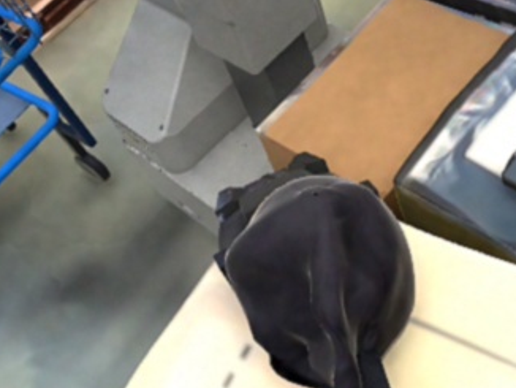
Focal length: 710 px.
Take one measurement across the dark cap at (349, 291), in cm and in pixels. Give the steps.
True span ≈ 15.4 cm
Opposite edges: (253, 339), (412, 261)
Span in the image = √((412 - 253)² + (339 - 261)²) = 177 px
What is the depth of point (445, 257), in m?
0.698
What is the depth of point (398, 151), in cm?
90.3
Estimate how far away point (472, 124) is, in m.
0.820
